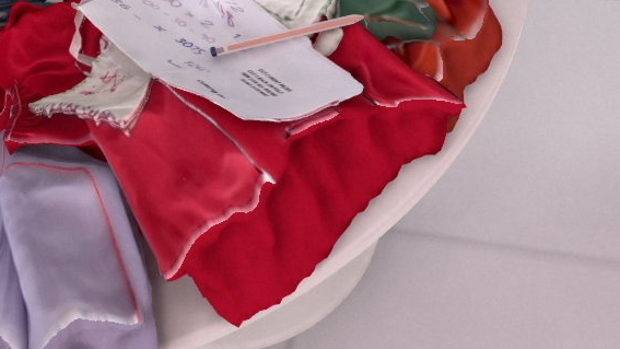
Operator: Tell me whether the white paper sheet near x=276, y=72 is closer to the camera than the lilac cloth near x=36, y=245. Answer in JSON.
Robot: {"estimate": false}
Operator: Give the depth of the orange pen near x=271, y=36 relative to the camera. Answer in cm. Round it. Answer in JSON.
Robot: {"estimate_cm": 52}
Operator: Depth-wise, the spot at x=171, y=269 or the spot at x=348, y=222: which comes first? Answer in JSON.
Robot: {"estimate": "spot at x=171, y=269"}
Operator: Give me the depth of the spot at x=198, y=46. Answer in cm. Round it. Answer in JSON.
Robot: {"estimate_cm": 54}
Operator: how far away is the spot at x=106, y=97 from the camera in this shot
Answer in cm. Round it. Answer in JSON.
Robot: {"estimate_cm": 51}
